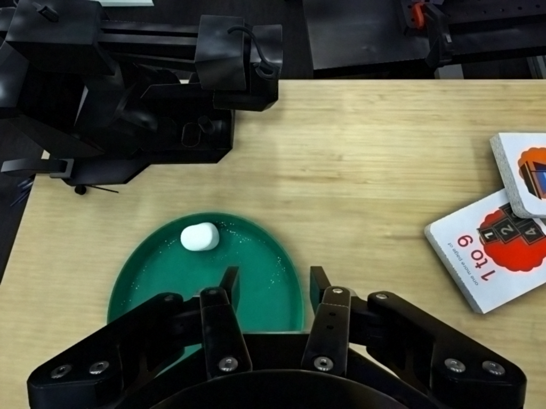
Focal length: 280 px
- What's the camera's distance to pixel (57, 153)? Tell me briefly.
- Approximately 12.3 in.
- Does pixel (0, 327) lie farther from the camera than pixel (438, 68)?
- No
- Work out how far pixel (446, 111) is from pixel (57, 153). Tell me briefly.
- About 17.4 in apart.
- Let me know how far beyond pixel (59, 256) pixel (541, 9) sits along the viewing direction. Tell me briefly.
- I'd say 3.6 in.
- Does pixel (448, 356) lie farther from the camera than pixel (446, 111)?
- No
